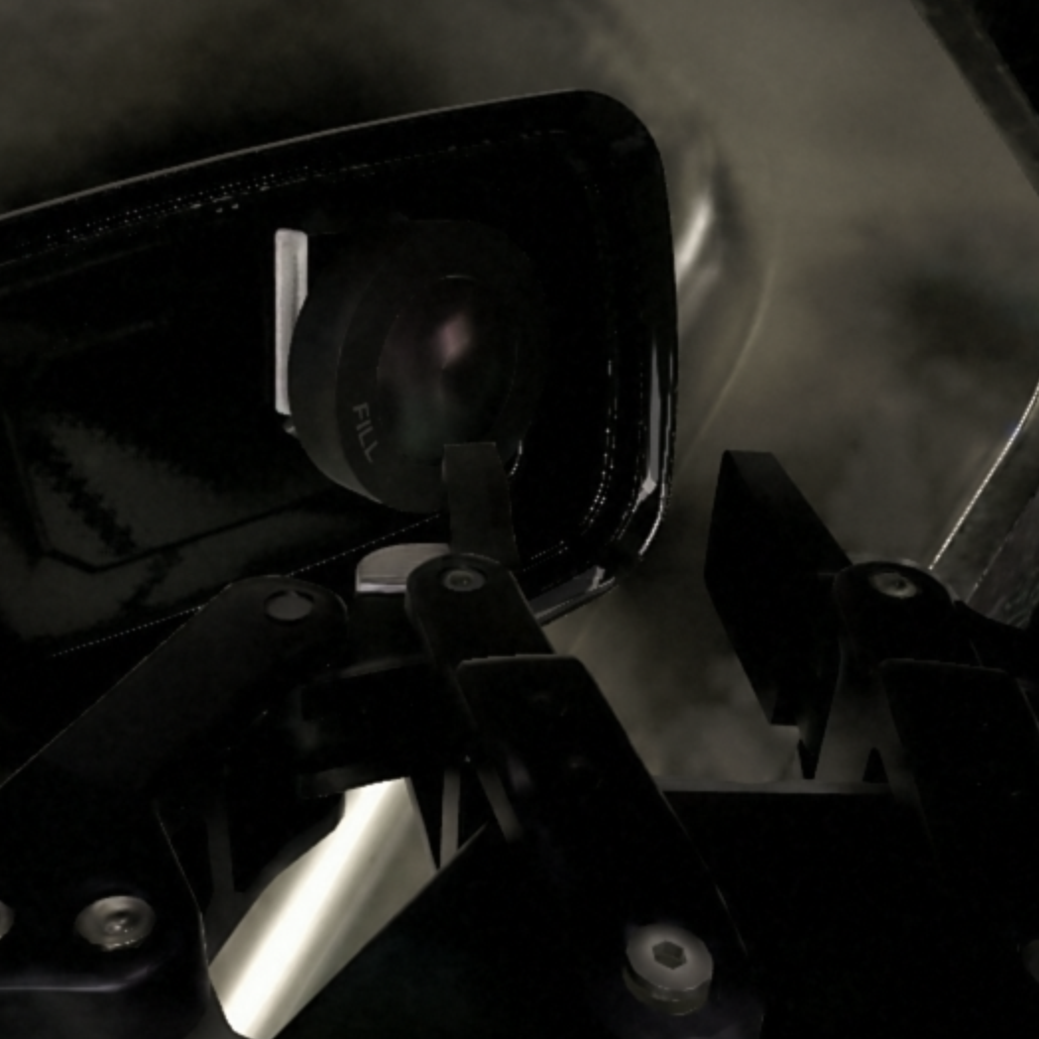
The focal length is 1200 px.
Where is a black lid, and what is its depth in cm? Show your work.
Location: (453, 355)
Opposite edges: (412, 220), (412, 511)
Apparent size = 511 − 220 = 291 px
Real size ≈ 7.8 cm
Distance = focal length × real size ÷ apparent size = 1200 × 7.8 ÷ 291 = 32.2 cm
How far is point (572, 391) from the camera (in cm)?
37.1
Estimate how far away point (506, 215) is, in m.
0.356
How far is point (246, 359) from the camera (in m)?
0.334
